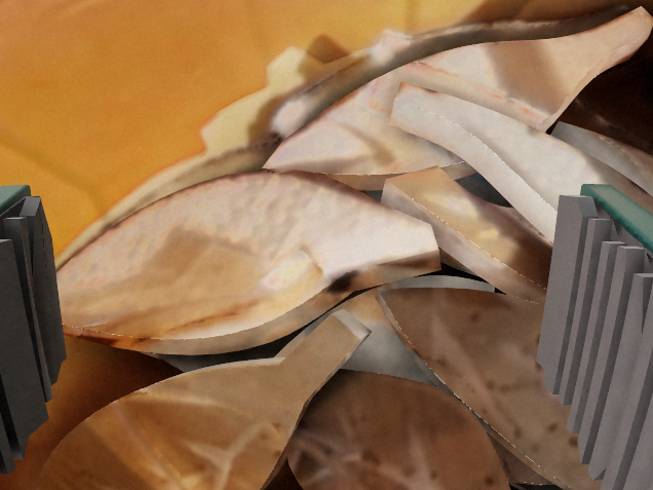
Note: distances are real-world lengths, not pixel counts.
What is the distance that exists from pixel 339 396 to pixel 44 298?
0.090 m

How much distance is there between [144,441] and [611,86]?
0.188 meters

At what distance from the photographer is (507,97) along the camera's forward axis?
0.617 ft

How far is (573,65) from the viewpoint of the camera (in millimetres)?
190

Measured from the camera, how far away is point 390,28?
188mm

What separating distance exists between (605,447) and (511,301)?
9.7cm

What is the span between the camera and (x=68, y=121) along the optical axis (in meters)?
0.146

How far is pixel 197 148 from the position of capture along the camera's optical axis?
0.195m

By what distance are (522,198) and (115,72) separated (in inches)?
4.03

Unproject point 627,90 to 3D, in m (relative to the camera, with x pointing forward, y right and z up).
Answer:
(0.219, 0.105, 0.053)

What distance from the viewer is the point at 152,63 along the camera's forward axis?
152mm

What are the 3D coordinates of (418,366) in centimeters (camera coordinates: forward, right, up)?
(16.4, 2.3, -2.9)

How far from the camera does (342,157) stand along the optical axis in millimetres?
187

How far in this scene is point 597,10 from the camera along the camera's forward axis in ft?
0.658
